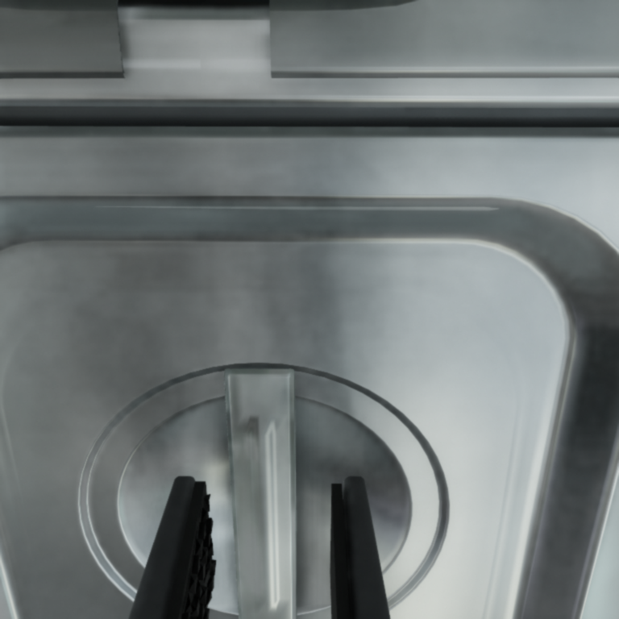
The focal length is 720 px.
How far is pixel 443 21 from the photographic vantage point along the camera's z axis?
10.0 cm

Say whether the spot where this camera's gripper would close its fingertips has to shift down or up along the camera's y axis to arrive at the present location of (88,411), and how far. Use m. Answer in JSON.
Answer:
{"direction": "up", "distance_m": 0.025}

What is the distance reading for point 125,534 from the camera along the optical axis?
6.18 inches

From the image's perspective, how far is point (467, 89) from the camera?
0.346ft

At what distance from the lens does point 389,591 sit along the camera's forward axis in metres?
0.17

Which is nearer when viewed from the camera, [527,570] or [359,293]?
[359,293]

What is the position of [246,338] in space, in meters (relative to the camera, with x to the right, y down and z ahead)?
(-0.012, 0.005, 0.132)

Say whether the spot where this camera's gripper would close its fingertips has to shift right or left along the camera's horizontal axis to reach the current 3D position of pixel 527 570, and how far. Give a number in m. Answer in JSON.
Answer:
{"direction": "right", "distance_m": 0.056}

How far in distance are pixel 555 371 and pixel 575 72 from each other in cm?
5.6

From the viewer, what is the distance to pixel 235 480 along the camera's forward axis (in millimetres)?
148

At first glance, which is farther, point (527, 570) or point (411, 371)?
point (527, 570)

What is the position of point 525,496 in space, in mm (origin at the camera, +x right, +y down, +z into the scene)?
(45, 39, 150)

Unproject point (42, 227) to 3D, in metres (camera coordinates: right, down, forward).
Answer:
(-0.045, -0.014, 0.120)

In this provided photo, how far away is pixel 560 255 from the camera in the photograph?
121 millimetres

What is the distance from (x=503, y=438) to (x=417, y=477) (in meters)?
0.02

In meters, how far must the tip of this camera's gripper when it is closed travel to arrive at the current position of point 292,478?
0.01

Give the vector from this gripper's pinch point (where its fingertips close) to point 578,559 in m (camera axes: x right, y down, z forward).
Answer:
(0.064, 0.007, 0.001)

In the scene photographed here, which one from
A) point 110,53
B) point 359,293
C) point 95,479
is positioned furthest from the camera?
point 95,479

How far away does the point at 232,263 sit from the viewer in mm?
125

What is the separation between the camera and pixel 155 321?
131 mm

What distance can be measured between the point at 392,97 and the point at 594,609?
116mm

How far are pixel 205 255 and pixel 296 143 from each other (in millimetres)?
28

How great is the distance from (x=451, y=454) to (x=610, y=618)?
0.05 metres

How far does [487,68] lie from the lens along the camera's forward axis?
0.337 ft

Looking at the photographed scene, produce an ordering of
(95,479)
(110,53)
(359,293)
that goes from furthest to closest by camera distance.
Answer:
(95,479) > (359,293) > (110,53)

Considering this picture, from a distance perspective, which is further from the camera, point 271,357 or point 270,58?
point 271,357

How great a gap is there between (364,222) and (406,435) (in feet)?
0.16
